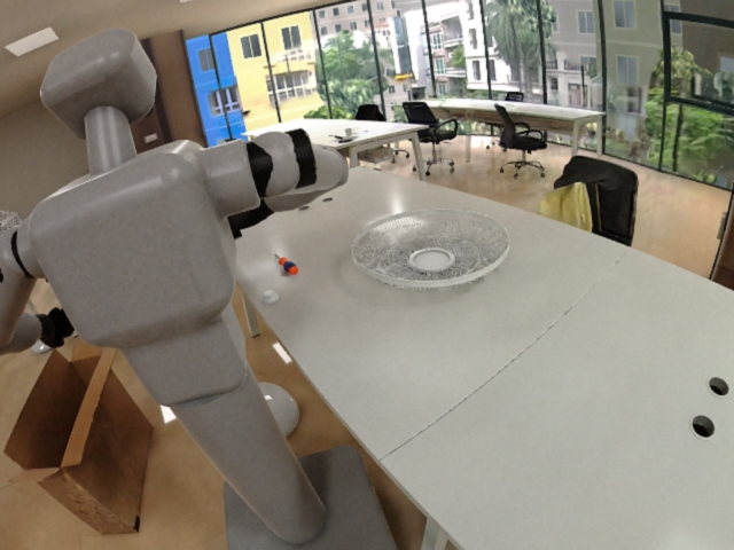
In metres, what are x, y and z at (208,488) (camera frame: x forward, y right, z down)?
(1.262, -0.651, 0.876)

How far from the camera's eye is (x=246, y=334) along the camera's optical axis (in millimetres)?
2160

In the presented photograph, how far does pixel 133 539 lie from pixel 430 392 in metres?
1.40

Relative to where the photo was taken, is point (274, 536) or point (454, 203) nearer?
point (274, 536)

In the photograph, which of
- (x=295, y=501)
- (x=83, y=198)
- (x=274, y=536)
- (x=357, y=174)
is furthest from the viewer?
(x=357, y=174)

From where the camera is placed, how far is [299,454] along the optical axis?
54.98 inches

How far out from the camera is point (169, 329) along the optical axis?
0.45m

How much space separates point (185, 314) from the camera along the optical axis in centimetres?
43.4

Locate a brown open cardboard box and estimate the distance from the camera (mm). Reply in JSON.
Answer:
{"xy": [75, 452], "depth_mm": 860}

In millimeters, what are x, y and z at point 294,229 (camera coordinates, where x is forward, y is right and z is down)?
(1445, -287, -178)

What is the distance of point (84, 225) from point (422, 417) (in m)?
0.59

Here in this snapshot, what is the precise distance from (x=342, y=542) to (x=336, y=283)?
738 millimetres

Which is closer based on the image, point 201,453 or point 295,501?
point 295,501

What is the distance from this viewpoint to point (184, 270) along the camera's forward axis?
0.41 m

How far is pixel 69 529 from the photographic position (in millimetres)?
1005

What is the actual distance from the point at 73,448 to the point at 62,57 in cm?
117.2

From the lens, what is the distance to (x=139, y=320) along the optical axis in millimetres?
416

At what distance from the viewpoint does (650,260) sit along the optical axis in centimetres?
89.4
